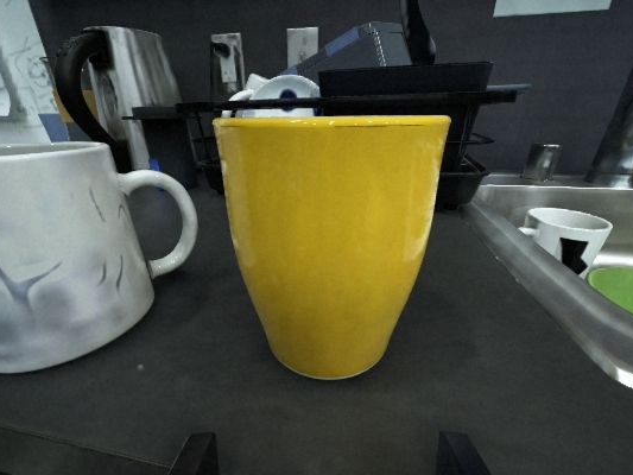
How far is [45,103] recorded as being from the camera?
0.883 meters

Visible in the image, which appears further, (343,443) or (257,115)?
(257,115)

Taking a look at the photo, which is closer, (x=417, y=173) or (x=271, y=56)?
(x=417, y=173)

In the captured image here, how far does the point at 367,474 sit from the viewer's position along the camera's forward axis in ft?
0.299

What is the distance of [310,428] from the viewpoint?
0.344 feet

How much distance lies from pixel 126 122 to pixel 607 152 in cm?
77.7

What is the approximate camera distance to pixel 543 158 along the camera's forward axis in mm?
458

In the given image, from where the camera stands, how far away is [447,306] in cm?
17.0

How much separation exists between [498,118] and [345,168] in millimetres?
635

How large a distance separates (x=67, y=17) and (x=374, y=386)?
0.957 m

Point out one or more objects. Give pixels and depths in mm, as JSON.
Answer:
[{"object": "black utensil", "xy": [418, 39], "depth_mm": 267}, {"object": "white mug", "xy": [26, 217], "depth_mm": 109}, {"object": "yellow mug", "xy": [291, 192], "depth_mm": 78}, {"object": "black dish rack", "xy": [489, 95], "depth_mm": 252}]

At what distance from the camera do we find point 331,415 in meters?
0.109

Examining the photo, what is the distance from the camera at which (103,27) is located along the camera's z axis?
421mm

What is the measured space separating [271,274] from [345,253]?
0.027 meters

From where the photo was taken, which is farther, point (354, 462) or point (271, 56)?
point (271, 56)

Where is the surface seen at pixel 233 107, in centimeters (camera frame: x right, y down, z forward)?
(-9.9, -15.5, 32.9)

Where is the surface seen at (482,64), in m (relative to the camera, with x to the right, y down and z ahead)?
(0.149, -0.155, 0.248)

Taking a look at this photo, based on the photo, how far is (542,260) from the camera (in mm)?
218
